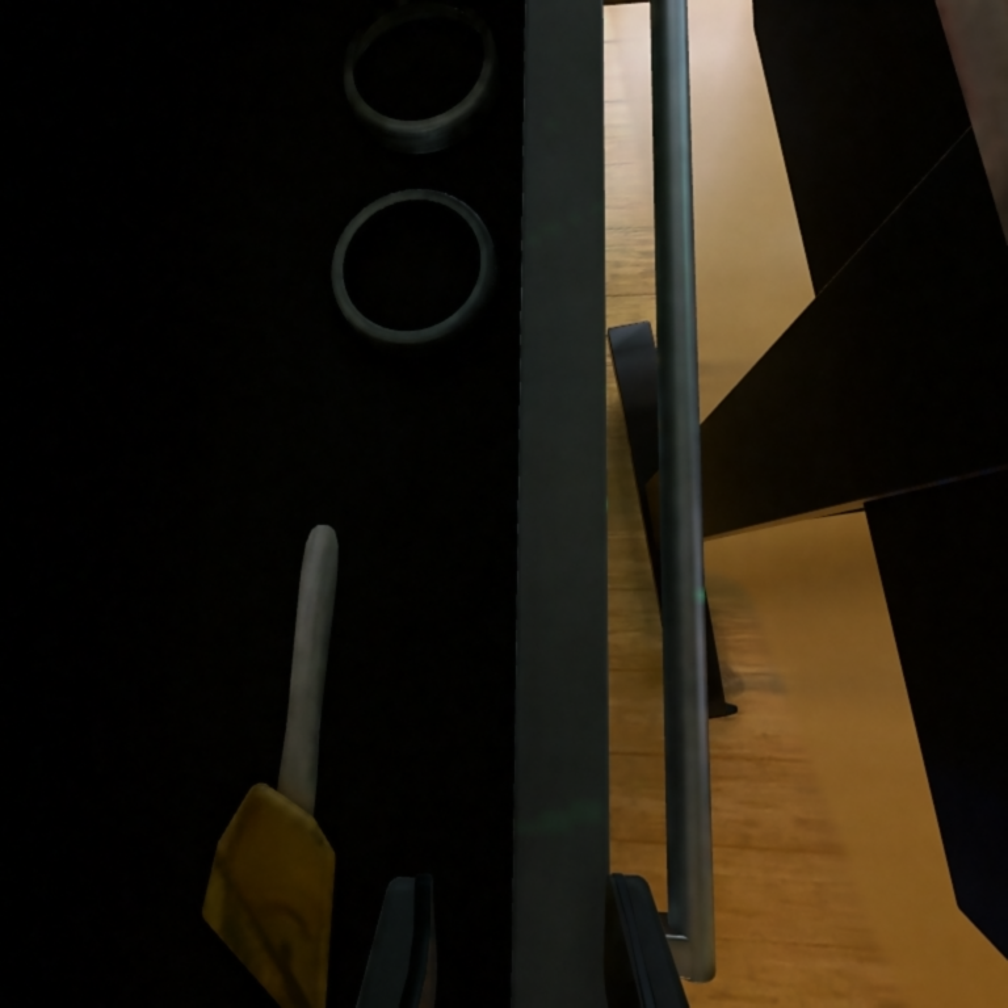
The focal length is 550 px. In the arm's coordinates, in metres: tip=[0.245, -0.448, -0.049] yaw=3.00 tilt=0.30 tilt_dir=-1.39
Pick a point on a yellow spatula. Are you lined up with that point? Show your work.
Yellow spatula: pixel (276, 897)
Spot straight below the gripper: (529, 820)
Error right in the image ≈ -0.127 m
Error up in the image ≈ -0.092 m
Image right, in the arm's axes = (cos(yaw), sin(yaw)) = (cos(3.00), sin(3.00)) = (-0.990, 0.141)
Image up, in the arm's axes = (-sin(yaw), cos(yaw)) = (-0.141, -0.990)
Move = error right · image right + error up · image up = -0.127 · (-0.990, 0.141) + (-0.092) · (-0.141, -0.990) = (0.139, 0.073) m
Target = tip + move = (0.245, -0.448) + (0.139, 0.073) = (0.384, -0.375) m
Distance to move = √(0.139² + 0.073²) = 0.157 m
Lined up (within 0.02 m)? 0.157 ≥ 0.02, so no
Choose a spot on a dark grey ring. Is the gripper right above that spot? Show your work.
Dark grey ring: pixel (429, 344)
Spot straight below the gripper: (529, 820)
Error right in the image ≈ -0.058 m
Error up in the image ≈ 0.177 m
Image right, in the arm's axes = (cos(yaw), sin(yaw)) = (cos(3.00), sin(3.00)) = (-0.990, 0.141)
Image up, in the arm's axes = (-sin(yaw), cos(yaw)) = (-0.141, -0.990)
Move = error right · image right + error up · image up = -0.058 · (-0.990, 0.141) + 0.177 · (-0.141, -0.990) = (0.032, -0.183) m
Target = tip + move = (0.245, -0.448) + (0.032, -0.183) = (0.277, -0.631) m
Distance to move = √(0.032² + (-0.183)²) = 0.186 m
Lined up (within 0.02 m)? 0.186 ≥ 0.02, so no
